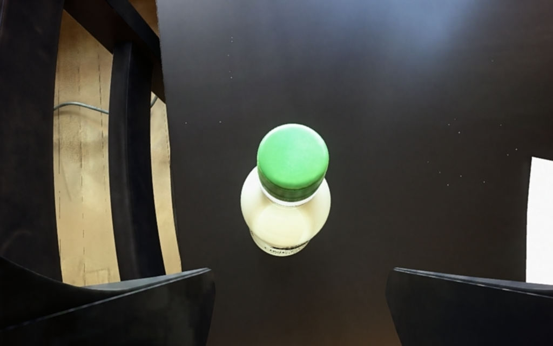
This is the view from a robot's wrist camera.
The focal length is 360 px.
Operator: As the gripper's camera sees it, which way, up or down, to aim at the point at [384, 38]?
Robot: Up
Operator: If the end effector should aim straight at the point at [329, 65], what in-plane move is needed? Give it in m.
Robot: Right by 0.040 meters; up by 0.007 meters
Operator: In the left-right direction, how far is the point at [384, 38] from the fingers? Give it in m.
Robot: Right by 0.091 meters
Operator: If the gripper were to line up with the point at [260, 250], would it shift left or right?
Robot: Left
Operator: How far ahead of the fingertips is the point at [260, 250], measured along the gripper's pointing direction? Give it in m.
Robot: 0.126 meters
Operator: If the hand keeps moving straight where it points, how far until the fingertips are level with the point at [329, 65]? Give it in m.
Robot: 0.245 meters
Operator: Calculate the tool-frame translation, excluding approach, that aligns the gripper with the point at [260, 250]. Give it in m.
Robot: Left by 0.020 meters; down by 0.102 meters
